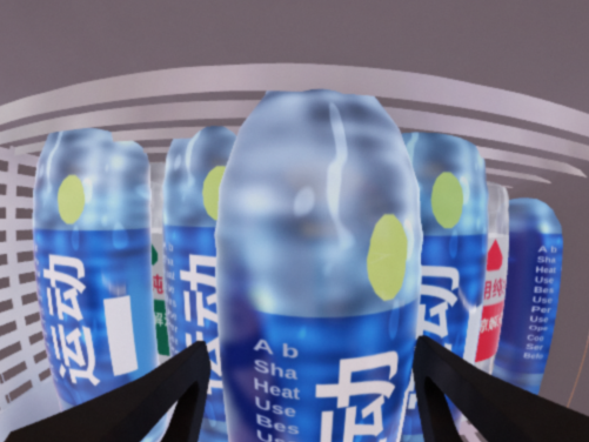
between the full white basket seen at (x=32, y=401) and the spot at pixel (x=323, y=185) which is further from camera

the full white basket seen at (x=32, y=401)

between the spot at pixel (x=54, y=313) and the blue drink bottle seen at (x=301, y=315) which is further from camera

the spot at pixel (x=54, y=313)

between the spot at pixel (x=263, y=306) and the spot at pixel (x=180, y=308) which is further from camera

the spot at pixel (x=180, y=308)

between the spot at pixel (x=116, y=289) and the spot at pixel (x=158, y=254) which is further from camera

the spot at pixel (x=158, y=254)

What's the camera depth reading for the spot at pixel (x=310, y=316)? Use centimetres. Round it.

8 centimetres

How far is the full white basket seen at (x=32, y=401) to the blue drink bottle seen at (x=301, y=315)? Use centimetres. Round it.

21 centimetres

From the spot at pixel (x=263, y=306), how far is the spot at pixel (x=180, y=308)? Use centimetres. Round it.

7 centimetres

